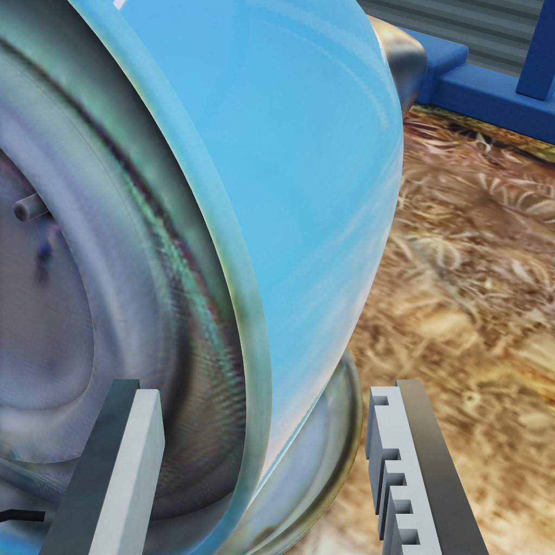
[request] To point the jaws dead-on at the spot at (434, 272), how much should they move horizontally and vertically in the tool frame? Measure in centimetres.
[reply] Right by 7.6 centimetres; down by 8.5 centimetres.
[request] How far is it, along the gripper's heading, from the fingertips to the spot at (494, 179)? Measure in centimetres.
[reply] Roughly 29.9 centimetres.
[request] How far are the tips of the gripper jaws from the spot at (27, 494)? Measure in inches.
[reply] Roughly 4.5 inches.
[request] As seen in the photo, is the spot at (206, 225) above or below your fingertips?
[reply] Above.
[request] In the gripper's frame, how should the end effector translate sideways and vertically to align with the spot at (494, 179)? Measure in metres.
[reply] Right by 0.133 metres; down by 0.078 metres.
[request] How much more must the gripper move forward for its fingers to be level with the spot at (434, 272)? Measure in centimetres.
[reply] Roughly 19.6 centimetres.
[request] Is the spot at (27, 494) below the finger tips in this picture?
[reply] Yes.
